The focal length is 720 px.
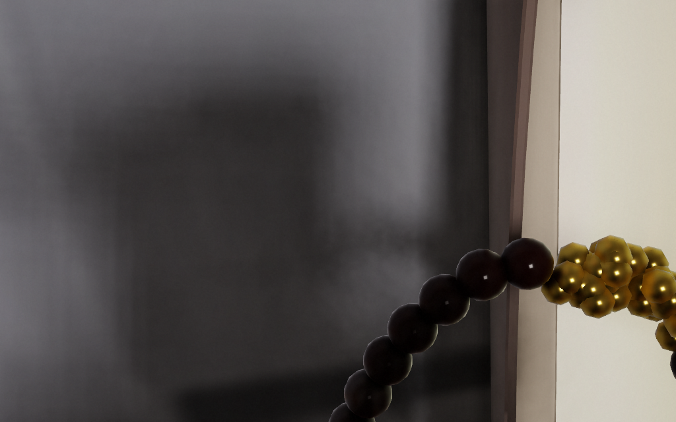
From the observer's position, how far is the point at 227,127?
13.7cm

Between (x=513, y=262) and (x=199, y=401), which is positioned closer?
(x=513, y=262)

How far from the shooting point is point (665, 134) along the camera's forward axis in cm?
12.8

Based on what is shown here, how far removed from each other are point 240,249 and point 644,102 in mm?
80

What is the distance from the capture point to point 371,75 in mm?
134

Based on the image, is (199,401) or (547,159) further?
(199,401)

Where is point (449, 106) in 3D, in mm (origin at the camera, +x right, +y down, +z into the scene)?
(21, -20, 135)

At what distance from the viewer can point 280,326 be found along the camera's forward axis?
148 millimetres

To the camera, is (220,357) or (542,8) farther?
(220,357)

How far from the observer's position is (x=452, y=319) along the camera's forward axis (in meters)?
0.076

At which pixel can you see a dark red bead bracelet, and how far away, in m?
[529, 267], 0.073 m

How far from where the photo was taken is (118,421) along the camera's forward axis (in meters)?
0.156

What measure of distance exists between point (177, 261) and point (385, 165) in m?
0.046

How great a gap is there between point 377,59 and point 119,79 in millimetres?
49

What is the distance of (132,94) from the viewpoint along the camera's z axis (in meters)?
0.136

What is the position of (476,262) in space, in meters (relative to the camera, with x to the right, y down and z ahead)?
(0.014, 0.005, 0.074)

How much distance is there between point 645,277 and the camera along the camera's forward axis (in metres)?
0.074

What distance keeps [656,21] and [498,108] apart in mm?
34
